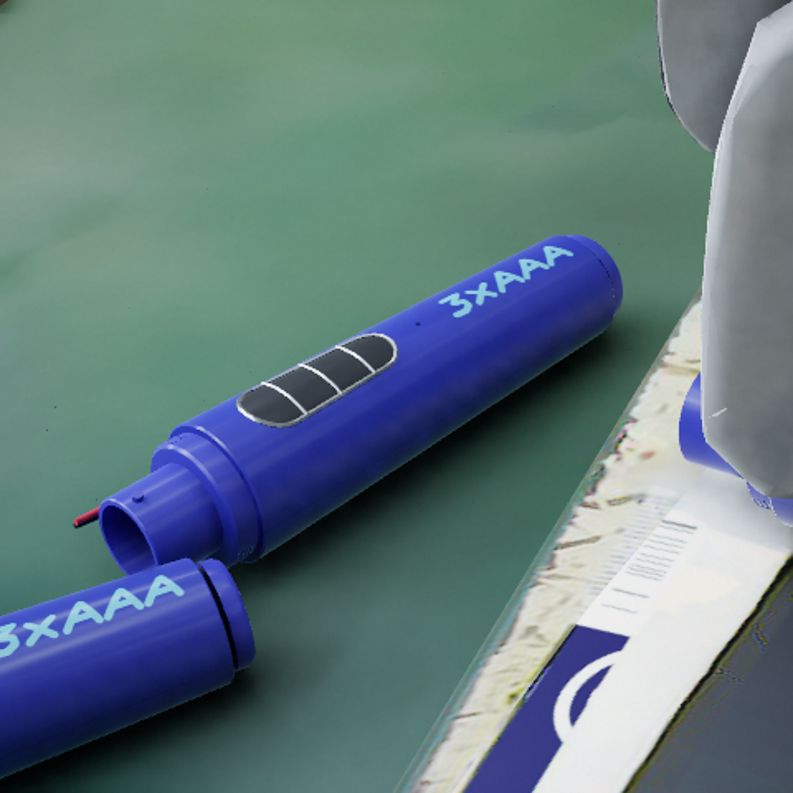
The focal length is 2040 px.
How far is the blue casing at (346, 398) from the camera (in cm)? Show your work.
Real span ≈ 3.7 cm
Endpoints: (318, 353), (393, 470)
Span in pixels = √((393 - 318)² + (470 - 353)²) = 139 px
Distance = focal length × real span / span in pixels = 2040 × 3.7 / 139 = 54.3 cm
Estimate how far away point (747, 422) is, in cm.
28.1
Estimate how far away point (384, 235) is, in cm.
68.7
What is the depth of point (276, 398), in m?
0.529
